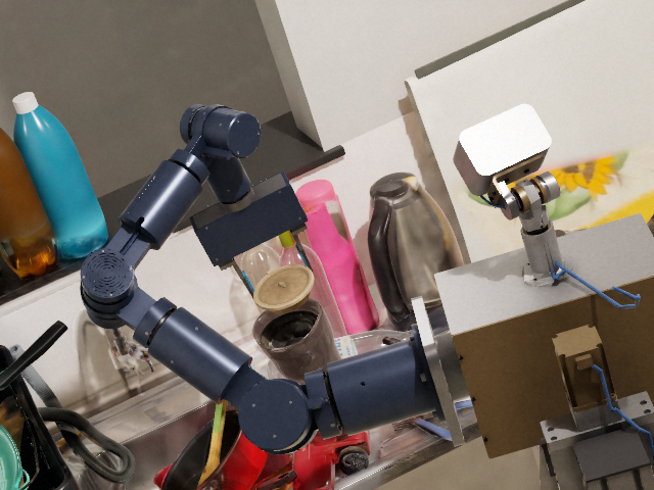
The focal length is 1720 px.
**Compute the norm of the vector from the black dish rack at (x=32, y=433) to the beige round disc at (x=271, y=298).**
Approx. 0.42 meters

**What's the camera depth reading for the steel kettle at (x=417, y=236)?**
Approx. 2.95 meters

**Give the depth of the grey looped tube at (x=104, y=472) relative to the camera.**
Approx. 2.91 meters

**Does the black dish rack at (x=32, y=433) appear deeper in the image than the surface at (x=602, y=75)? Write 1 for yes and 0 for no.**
0

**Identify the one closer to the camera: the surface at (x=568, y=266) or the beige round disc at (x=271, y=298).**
The surface at (x=568, y=266)

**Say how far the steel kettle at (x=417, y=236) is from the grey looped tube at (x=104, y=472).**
Approx. 0.66 meters

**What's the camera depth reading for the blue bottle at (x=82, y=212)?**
Approx. 2.95 meters

